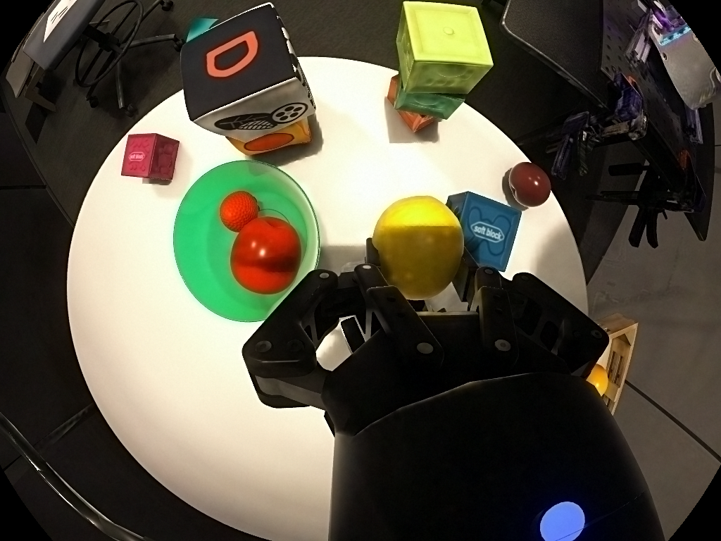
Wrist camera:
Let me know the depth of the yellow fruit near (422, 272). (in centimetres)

about 13.7 cm

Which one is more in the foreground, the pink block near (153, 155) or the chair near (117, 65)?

the pink block

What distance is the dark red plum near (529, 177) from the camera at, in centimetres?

about 25.3 cm

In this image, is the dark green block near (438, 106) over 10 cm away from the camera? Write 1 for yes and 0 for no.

1

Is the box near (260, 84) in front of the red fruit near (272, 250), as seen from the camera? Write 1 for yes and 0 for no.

1

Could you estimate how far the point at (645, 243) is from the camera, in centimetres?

about 80.5 cm

